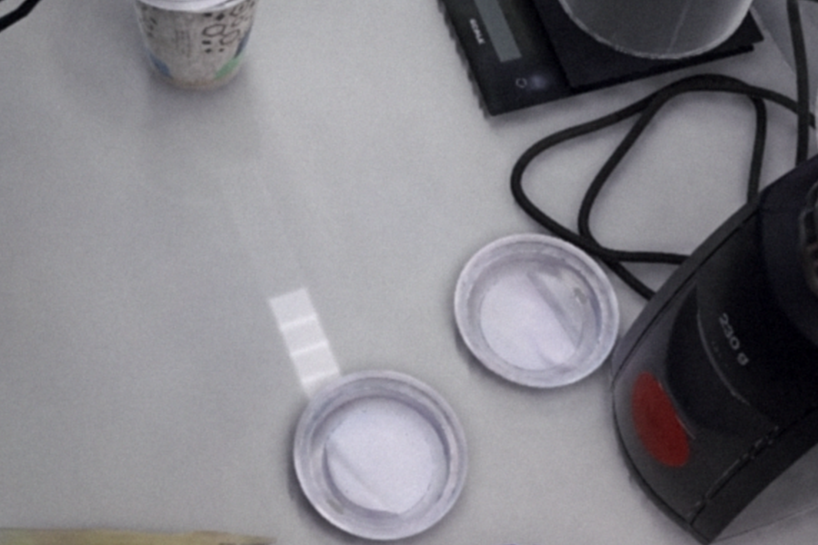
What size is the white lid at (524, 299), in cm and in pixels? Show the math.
True span: about 9.2 cm
Edges: (477, 251), (594, 369)
Apparent span = sqrt((594 - 477)^2 + (369 - 251)^2) = 166 px
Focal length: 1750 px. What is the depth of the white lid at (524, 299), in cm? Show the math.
Distance from the camera = focal length * true span / apparent span = 1750 * 9.2 / 166 = 97.0 cm
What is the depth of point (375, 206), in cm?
103.5
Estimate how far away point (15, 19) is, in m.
0.778
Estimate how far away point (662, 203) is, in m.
1.048
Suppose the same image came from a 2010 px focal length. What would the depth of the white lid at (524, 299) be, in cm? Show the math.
Distance from the camera = focal length * true span / apparent span = 2010 * 9.2 / 166 = 111.4 cm
